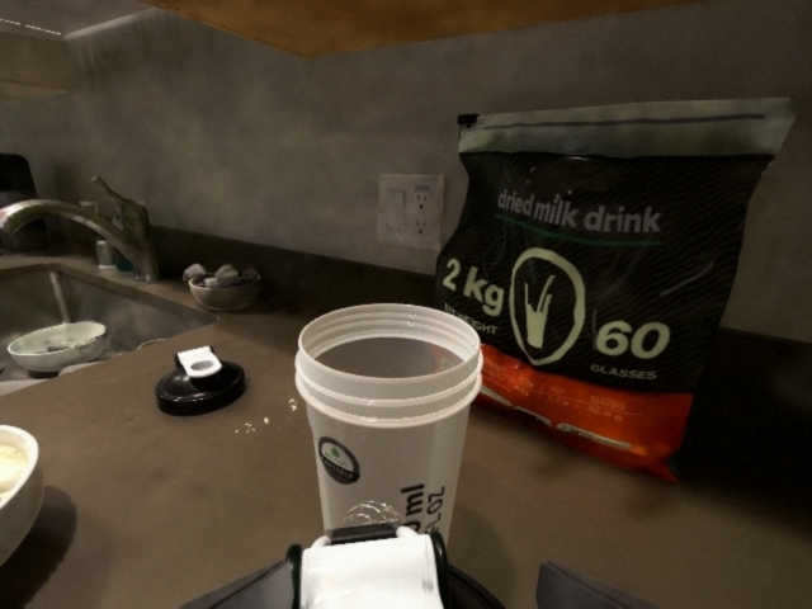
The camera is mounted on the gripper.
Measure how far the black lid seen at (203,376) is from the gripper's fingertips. The fingertips are 39.5 centimeters from the black lid seen at (203,376).
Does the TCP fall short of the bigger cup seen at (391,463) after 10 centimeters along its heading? no
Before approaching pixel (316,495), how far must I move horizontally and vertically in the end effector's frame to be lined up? To center pixel (316,495) on the tool axis, the gripper moves 7.8 centimeters left and 16.8 centimeters down.
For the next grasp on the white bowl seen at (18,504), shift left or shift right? Confirmed: left.
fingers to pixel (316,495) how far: About 26.9 centimeters.
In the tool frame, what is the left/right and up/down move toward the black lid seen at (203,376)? The sideways and vertical offset from the gripper's axis to the black lid seen at (203,376) is 22.2 centimeters left and 11.4 centimeters down.
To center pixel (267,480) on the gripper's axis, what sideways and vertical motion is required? Aligning the claw with pixel (267,480) in the end effector's frame takes 12.5 centimeters left and 16.6 centimeters down.
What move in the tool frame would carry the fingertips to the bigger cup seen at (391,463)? The fingertips will meet the bigger cup seen at (391,463) after a gripper-frame move of 0.8 centimeters left, 3.0 centimeters down and 7.2 centimeters forward.
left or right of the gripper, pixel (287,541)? left
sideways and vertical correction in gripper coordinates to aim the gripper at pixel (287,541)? The alignment correction needed for pixel (287,541) in the end effector's frame is 9.0 centimeters left and 16.9 centimeters down.
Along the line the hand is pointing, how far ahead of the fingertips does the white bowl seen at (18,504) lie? 12.3 centimeters forward.
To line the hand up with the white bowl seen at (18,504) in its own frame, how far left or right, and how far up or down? To center the white bowl seen at (18,504) on the tool axis, the gripper moves 24.2 centimeters left and 10.4 centimeters down.
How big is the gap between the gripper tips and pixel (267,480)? approx 29.6 centimeters
